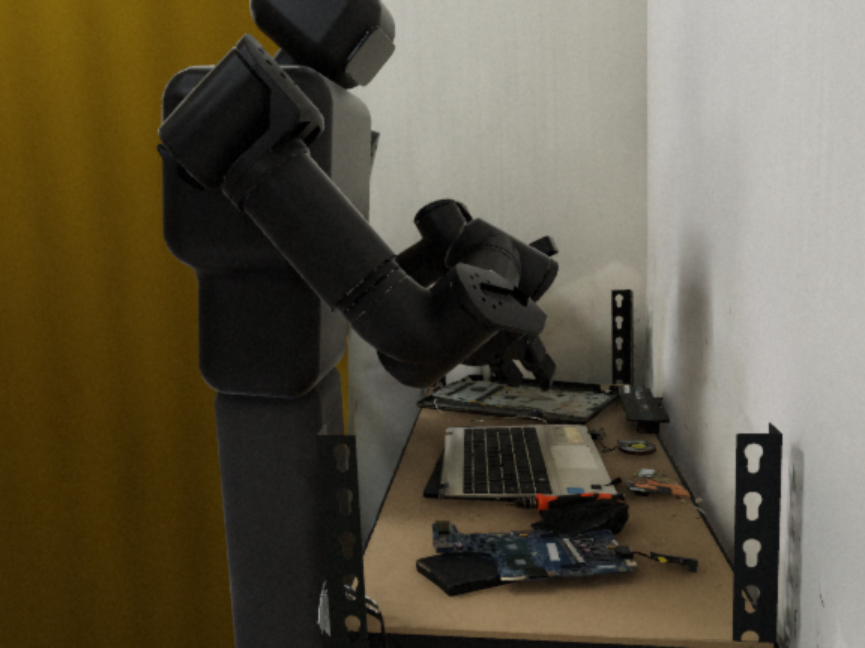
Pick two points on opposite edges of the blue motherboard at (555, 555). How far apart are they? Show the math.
Actual span ≈ 18.5 cm
Opposite edges: (434, 548), (633, 560)
Span in the image = √((633 − 434)² + (560 − 548)²) = 199 px
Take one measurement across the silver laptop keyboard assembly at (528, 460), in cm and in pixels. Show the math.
Actual span ≈ 20.1 cm
Opposite edges: (443, 462), (601, 460)
Span in the image = √((601 − 443)² + (462 − 460)²) = 158 px
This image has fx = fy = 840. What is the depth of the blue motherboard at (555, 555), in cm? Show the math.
Depth = focal length × actual span ÷ span in the image = 840 × 18.5 ÷ 199 = 78.1 cm
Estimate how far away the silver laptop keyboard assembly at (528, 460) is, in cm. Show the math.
Depth = focal length × actual span ÷ span in the image = 840 × 20.1 ÷ 158 = 106.9 cm
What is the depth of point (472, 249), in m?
1.02
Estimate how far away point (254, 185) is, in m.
0.80
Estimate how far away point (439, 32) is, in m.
1.50
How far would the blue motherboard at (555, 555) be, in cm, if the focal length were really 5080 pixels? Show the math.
Depth = focal length × actual span ÷ span in the image = 5080 × 18.5 ÷ 199 = 472.3 cm
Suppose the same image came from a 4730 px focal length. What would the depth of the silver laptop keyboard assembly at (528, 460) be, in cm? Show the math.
Depth = focal length × actual span ÷ span in the image = 4730 × 20.1 ÷ 158 = 601.7 cm
